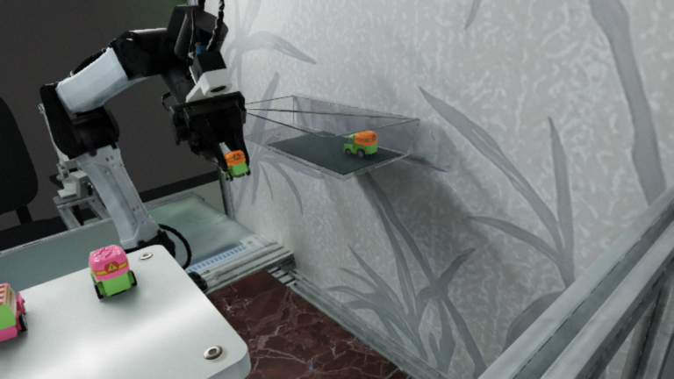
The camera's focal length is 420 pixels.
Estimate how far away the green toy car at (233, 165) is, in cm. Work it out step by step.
Real size ≈ 3.6 cm
Opposite edges: (229, 151), (237, 178)
Size in pixels = √((237 − 229)² + (178 − 151)²) = 28 px
Distance from the camera = focal length × real size ÷ size in pixels = 420 × 3.6 ÷ 28 = 54.0 cm
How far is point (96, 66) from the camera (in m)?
0.669
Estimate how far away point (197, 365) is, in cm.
26.0
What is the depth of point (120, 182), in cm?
78.7
